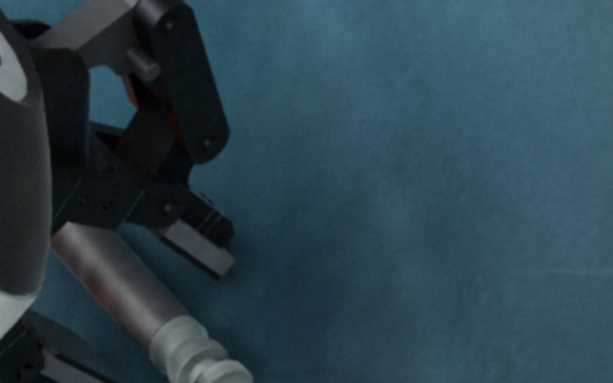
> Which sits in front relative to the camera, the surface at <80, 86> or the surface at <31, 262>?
The surface at <31, 262> is in front.
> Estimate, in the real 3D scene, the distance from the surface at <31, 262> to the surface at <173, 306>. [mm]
Around 277 mm.
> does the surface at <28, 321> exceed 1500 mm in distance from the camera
No.
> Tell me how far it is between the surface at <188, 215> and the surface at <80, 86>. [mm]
Straight line: 78 mm.
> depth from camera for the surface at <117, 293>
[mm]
Around 803 mm.
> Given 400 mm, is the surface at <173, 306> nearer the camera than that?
No.
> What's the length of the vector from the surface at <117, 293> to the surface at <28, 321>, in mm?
They're about 31 mm apart.
